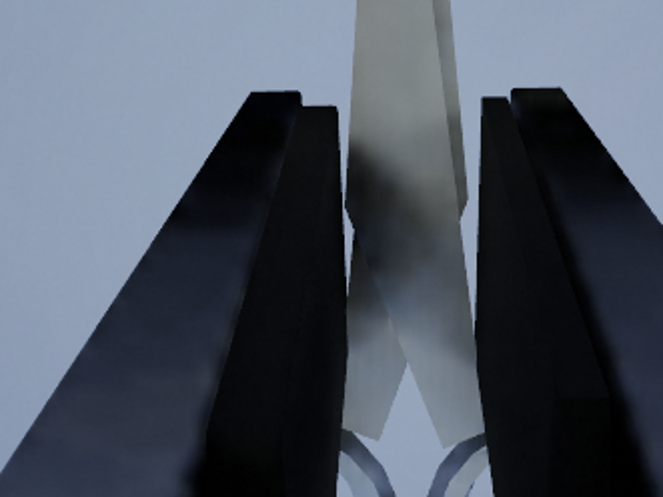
- Range to the silver scissors at <397, 327>, in centimeters? Answer in JSON.
- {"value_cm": 7.7}
- Find the distance between the spot at <115, 245> and the camera. (in centimeters) Answer in JSON.
- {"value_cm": 8.1}
- The silver scissors at <397, 327> from the spot at <433, 219>, distance, in centimeters? Answer in JSON.
- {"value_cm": 1.1}
- Quick one: depth of the spot at <433, 219>, in centimeters? Answer in JSON.
- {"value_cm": 7.2}
- When you look at this photo, can you tell me which of the two, the spot at <289, 179> or the spot at <437, 495>, is positioned farther away from the camera that took it? Answer in JSON.
- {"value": "spot at <437, 495>"}
- Estimate depth: the spot at <567, 395>. (in centimeters) Answer in JSON.
- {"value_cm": 3.6}
